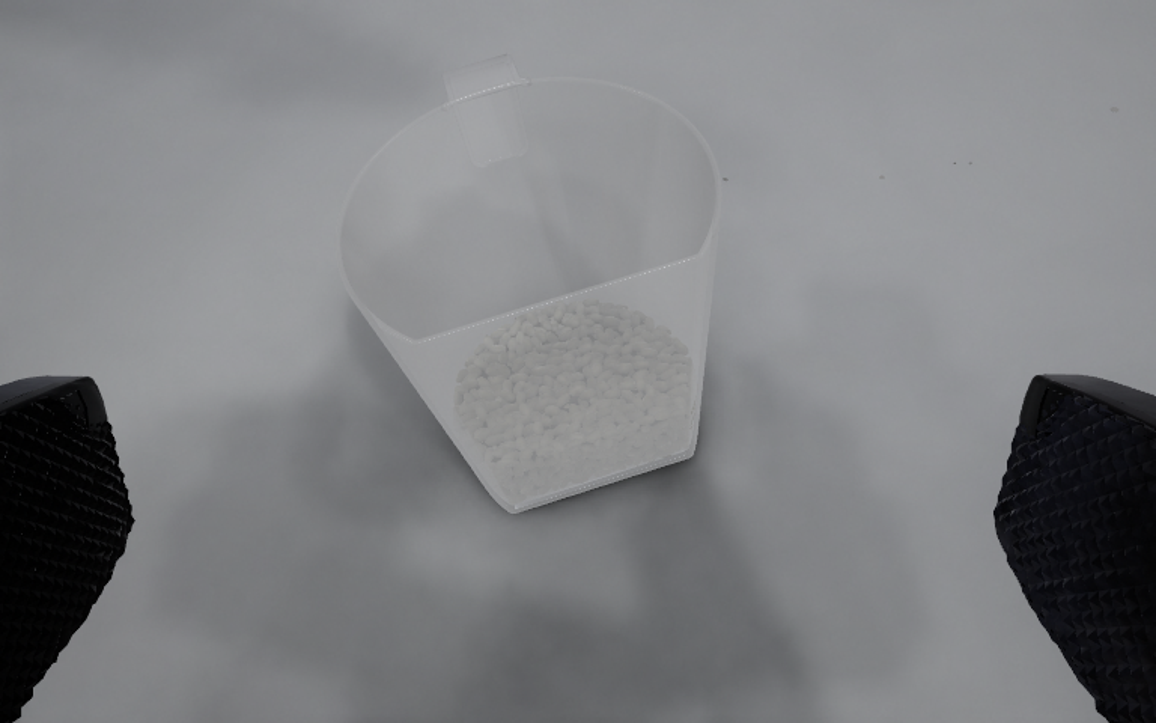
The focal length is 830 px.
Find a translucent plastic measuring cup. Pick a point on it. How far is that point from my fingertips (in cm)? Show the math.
Where the fingertips would meet: at (559, 434), depth ≈ 9.5 cm
Translucent plastic measuring cup: at (504, 241), depth ≈ 20.0 cm
Forward = object depth − fingertip depth = 20.0 − 9.5 = 10.5 cm
Right of the fingertips ≈ -1.5 cm
Down from the fingertips ≈ -3.7 cm
Total distance = √(forward² + right² + down²) = √(10.5² + (-1.5)² + (-3.7)²) = 11.2 cm
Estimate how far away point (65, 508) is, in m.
0.084
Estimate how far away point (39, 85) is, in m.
0.351
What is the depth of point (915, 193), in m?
0.246
